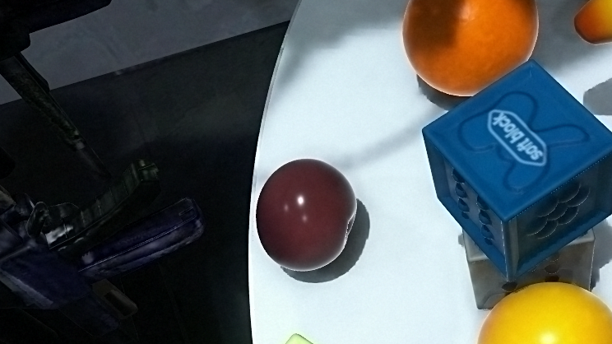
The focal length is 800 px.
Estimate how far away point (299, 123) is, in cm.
46.1
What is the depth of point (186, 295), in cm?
128.8
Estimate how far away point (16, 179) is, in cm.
147.2
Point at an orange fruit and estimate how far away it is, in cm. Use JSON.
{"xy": [484, 11], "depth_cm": 39.0}
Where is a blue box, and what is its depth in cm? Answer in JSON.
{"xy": [516, 180], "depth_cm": 29.3}
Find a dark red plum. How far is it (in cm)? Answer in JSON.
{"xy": [309, 202], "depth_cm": 37.1}
